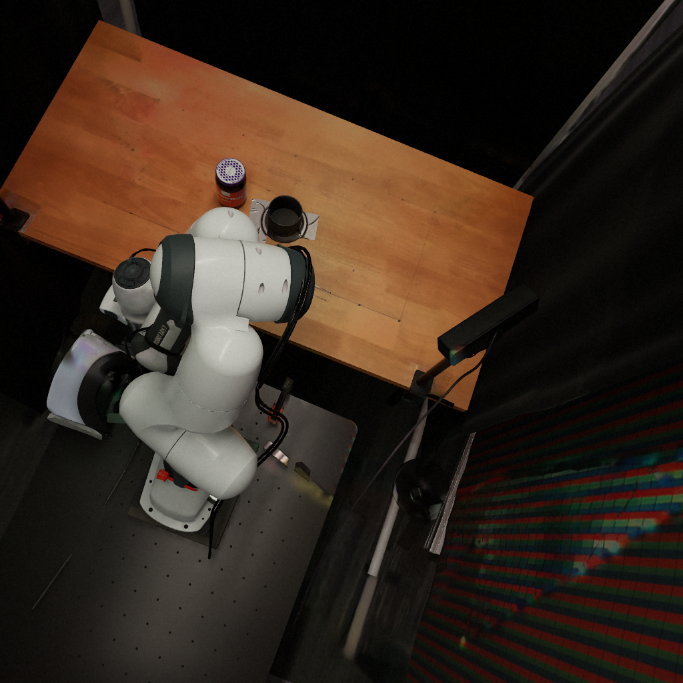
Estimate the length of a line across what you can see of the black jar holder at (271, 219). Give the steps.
Actual span ~ 11.3 cm
Edges: (283, 195), (284, 243)
Apparent span = sqrt((284 - 283)**2 + (243 - 195)**2) = 48 px
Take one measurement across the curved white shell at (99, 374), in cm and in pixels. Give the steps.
Actual span ~ 18.6 cm
Edges: (78, 430), (111, 343)
Apparent span = sqrt((111 - 78)**2 + (430 - 343)**2) = 93 px
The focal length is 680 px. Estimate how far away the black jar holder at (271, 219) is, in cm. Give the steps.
Depth = focal length * actual span / apparent span = 680 * 11.3 / 48 = 160.1 cm
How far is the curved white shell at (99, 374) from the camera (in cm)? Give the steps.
Depth = focal length * actual span / apparent span = 680 * 18.6 / 93 = 136.0 cm
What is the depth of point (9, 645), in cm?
136.5
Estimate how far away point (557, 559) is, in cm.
137.7
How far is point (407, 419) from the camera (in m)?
2.46
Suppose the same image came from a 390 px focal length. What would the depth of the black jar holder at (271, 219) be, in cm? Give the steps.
Depth = focal length * actual span / apparent span = 390 * 11.3 / 48 = 91.8 cm
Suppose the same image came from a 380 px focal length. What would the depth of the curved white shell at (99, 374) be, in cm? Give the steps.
Depth = focal length * actual span / apparent span = 380 * 18.6 / 93 = 76.0 cm
